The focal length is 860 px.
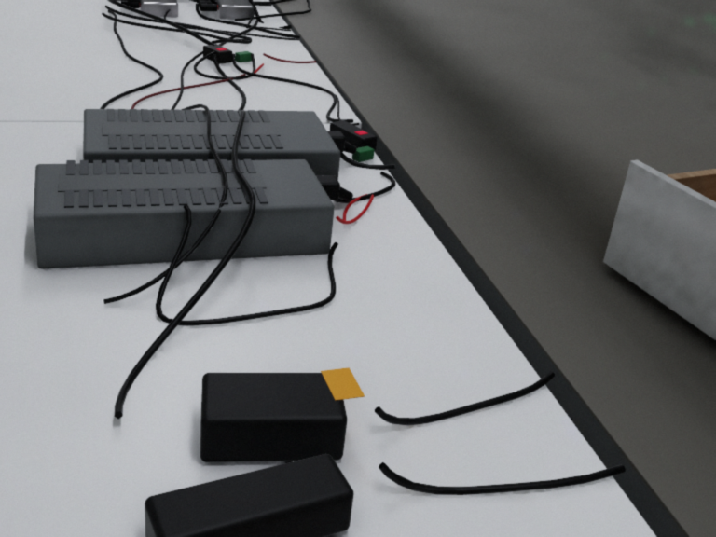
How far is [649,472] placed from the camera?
1.736ft

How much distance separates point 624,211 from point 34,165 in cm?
56.3

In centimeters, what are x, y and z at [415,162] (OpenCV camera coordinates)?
(6.3, -11.7, 94.2)

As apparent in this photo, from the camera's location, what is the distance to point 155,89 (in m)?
1.086

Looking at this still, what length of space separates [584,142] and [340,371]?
0.637 meters

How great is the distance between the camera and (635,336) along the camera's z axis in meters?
0.669

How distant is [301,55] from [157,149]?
1.830 feet

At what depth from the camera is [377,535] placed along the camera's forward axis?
46.9cm

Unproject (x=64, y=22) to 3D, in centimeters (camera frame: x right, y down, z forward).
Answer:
(-45.2, -37.9, 132.0)

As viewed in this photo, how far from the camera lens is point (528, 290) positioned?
71.5cm

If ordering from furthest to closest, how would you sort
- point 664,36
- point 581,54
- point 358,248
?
point 664,36 > point 581,54 > point 358,248

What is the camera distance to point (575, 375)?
613mm

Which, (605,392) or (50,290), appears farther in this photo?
(50,290)

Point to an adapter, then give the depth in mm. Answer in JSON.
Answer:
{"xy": [280, 402], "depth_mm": 506}

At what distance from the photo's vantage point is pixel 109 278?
0.676 m

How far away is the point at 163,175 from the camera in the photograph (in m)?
0.737

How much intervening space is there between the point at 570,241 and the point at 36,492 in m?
0.525
